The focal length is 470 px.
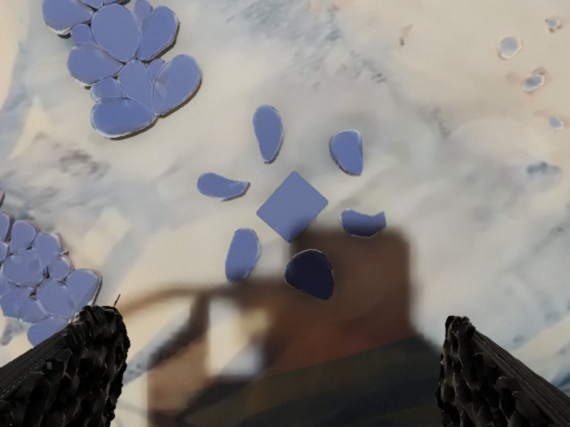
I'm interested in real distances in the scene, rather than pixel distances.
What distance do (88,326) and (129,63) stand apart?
11.6cm

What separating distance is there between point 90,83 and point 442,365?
149mm

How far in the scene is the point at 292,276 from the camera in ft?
0.593

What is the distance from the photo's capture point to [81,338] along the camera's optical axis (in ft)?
0.264

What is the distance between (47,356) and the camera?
2.91 inches

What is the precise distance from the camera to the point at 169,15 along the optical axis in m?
0.167

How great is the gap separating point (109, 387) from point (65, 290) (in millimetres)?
103

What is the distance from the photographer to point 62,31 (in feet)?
0.553

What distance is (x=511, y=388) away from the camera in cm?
7.0

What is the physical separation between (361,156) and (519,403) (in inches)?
4.61

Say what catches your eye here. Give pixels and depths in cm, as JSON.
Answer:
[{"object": "blue petal", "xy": [157, 28], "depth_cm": 16.8}]

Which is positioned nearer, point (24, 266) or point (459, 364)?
point (459, 364)

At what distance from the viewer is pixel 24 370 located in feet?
0.227

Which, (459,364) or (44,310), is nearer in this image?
(459,364)

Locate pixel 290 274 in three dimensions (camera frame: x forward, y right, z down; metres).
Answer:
(0.181, 0.002, 0.023)

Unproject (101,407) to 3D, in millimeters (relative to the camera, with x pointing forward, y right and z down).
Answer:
(89, -35, 37)

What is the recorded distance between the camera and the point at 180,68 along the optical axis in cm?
17.0
